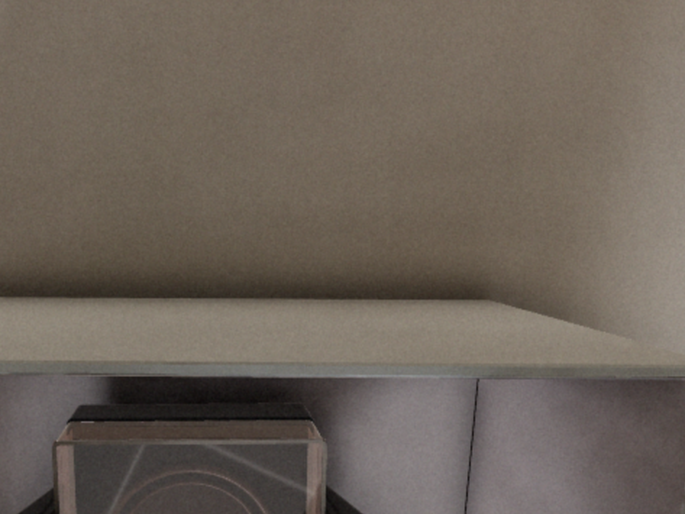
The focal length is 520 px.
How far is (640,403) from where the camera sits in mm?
76

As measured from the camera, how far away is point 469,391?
0.111m

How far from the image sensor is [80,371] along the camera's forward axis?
1.94 inches

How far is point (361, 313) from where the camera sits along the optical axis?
90 millimetres

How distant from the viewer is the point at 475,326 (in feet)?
0.274

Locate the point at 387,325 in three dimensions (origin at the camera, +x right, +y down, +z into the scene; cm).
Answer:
(0.5, 1.1, 8.1)

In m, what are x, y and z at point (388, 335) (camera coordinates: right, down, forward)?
(0.005, 0.012, 0.073)

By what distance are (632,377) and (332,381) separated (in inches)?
2.01

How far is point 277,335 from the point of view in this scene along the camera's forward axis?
0.226 feet

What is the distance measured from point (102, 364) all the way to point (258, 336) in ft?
0.073

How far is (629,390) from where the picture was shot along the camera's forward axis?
0.255 ft

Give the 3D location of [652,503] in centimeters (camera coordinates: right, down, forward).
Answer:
(3.6, 3.1, 7.3)

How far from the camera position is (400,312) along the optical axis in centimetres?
9.3

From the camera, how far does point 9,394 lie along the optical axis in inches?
3.40

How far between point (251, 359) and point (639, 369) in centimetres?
4.2
